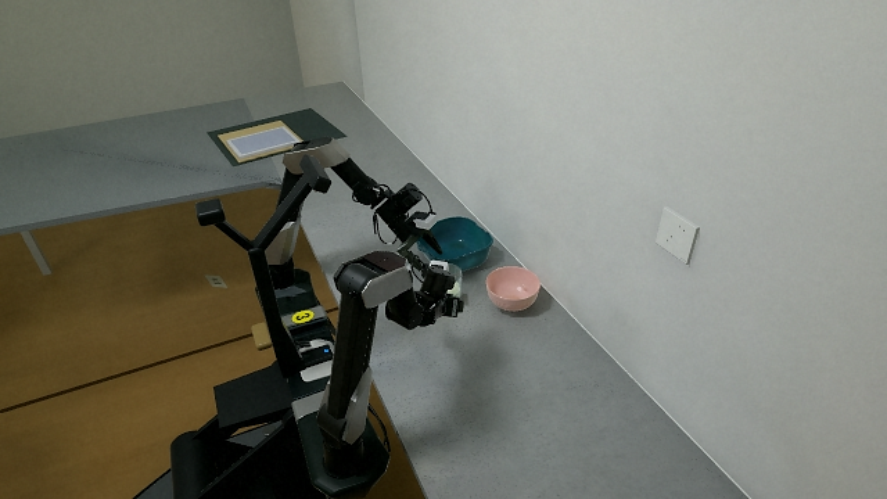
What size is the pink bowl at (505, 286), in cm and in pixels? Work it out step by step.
Actual size: about 14.5 cm
Edge pixels: (486, 288), (539, 288)
Apparent size = 539 - 486 = 53 px
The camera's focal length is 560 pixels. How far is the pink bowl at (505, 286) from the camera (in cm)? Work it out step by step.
Depth = focal length * actual size / apparent size = 560 * 14.5 / 53 = 153.2 cm
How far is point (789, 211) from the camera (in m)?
0.846
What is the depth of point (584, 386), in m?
1.316
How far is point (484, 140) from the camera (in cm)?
173.0
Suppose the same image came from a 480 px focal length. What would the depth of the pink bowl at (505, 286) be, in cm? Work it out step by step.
Depth = focal length * actual size / apparent size = 480 * 14.5 / 53 = 131.3 cm
